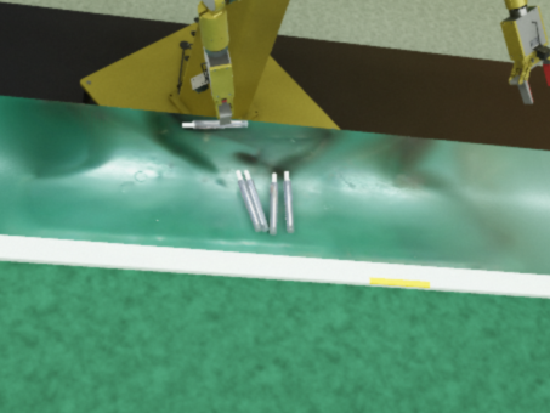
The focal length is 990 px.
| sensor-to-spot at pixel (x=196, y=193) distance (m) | 1.9 |
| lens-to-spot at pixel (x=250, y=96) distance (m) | 2.5 |
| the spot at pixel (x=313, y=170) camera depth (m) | 2.0 |
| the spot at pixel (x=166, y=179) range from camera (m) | 1.9 |
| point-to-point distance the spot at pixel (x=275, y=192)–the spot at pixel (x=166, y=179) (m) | 0.2 |
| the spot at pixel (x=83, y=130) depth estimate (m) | 1.9 |
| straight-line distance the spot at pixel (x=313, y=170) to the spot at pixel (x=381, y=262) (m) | 0.2 |
